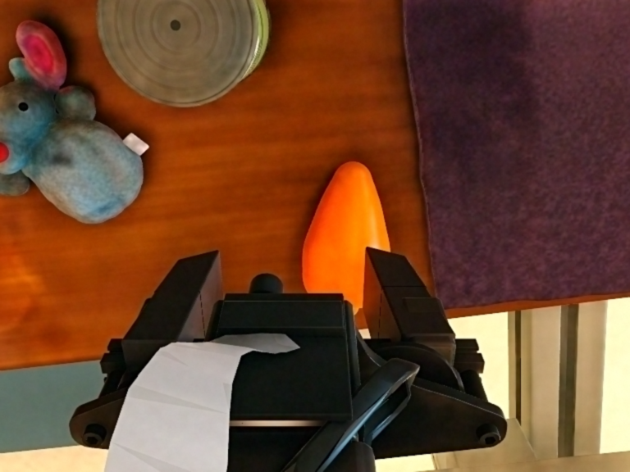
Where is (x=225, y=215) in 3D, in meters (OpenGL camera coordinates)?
(-0.036, 0.008, -0.236)

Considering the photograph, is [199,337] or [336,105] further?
[336,105]

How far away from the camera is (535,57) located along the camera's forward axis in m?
0.208

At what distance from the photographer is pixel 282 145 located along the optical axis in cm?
22.6

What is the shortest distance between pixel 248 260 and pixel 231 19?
4.30 inches

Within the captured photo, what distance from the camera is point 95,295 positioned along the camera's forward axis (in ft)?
0.812

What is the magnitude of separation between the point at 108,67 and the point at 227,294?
14.2 centimetres

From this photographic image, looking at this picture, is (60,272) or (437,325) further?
(60,272)

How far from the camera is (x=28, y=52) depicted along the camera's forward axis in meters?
0.203

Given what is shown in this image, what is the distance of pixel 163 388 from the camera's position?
0.066m

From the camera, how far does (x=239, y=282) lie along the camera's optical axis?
0.246m

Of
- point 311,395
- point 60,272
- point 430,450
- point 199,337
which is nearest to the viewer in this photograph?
point 311,395

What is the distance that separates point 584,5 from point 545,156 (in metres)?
0.053

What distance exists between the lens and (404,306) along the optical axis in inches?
6.08

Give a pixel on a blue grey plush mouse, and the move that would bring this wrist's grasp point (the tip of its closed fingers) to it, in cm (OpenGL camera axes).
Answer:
(67, 145), offset (-8.1, 4.6, -1.4)

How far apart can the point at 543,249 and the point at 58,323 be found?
20.5cm

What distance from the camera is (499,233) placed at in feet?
0.762

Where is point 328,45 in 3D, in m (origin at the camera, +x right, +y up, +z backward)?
(0.005, 0.070, -0.214)
